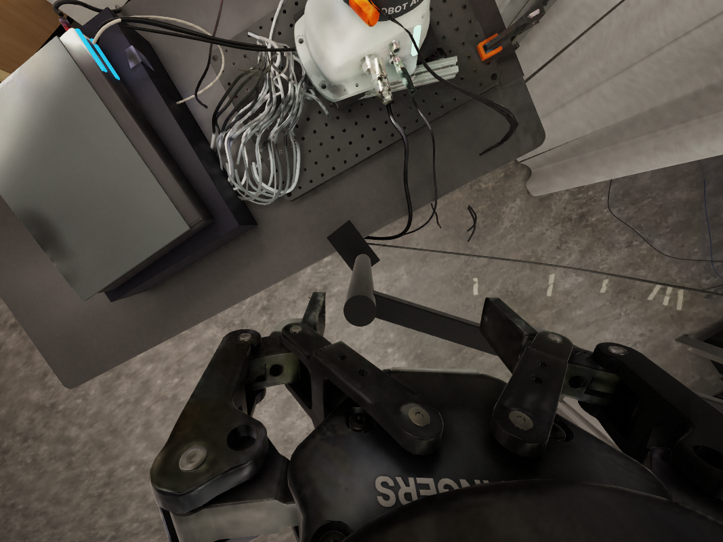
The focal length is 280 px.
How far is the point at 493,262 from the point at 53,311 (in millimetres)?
1719

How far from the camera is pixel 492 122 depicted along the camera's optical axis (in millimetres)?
549

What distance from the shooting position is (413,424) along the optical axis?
66 mm

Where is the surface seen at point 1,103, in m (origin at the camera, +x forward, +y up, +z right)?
(0.411, 0.264, -0.567)

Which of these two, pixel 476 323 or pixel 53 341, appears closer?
pixel 476 323

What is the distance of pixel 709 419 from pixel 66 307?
0.936 meters

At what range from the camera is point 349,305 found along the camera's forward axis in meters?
0.273

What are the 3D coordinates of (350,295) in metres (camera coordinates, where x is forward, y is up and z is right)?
(0.282, -0.024, -0.012)

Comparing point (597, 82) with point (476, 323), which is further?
point (597, 82)

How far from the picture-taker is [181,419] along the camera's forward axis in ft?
0.221

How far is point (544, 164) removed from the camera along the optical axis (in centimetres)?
135.7

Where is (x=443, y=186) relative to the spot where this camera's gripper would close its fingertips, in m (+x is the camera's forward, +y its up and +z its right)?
(0.398, 0.185, 0.138)

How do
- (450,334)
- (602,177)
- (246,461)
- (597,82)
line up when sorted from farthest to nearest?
1. (602,177)
2. (597,82)
3. (450,334)
4. (246,461)

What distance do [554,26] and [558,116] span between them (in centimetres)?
28.2

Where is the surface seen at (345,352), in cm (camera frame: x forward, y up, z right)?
(9.0, -2.6, -0.5)

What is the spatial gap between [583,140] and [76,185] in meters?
1.474

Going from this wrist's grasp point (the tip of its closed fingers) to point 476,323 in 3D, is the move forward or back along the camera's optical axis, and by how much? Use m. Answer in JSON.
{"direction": "forward", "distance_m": 0.149}

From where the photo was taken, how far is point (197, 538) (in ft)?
0.191

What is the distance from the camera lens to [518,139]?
0.554m

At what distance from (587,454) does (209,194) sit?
0.549m

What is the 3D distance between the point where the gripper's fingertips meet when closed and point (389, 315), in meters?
0.139

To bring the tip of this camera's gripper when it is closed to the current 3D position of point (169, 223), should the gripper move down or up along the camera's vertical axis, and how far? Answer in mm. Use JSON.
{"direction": "up", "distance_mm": 96}

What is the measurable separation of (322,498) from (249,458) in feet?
0.058

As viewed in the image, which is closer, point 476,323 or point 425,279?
point 476,323

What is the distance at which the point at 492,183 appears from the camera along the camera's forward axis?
1.496 m

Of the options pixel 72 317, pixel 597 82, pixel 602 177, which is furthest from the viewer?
pixel 602 177

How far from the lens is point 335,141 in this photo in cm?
53.9
